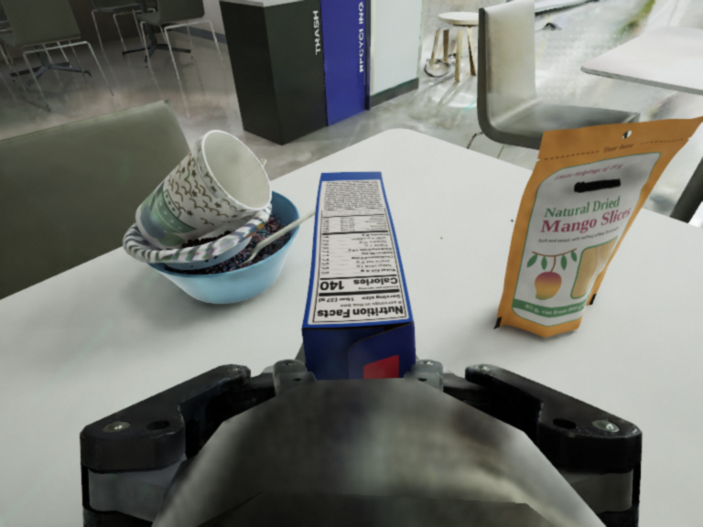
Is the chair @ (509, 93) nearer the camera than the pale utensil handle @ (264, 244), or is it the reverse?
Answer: pale utensil handle
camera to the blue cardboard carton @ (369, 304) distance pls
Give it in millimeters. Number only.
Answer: 147
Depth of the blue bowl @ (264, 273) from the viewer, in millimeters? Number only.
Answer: 432
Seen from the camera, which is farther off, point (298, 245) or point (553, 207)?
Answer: point (298, 245)
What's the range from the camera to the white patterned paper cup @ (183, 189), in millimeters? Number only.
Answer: 385
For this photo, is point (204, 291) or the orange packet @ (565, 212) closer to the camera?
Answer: orange packet @ (565, 212)
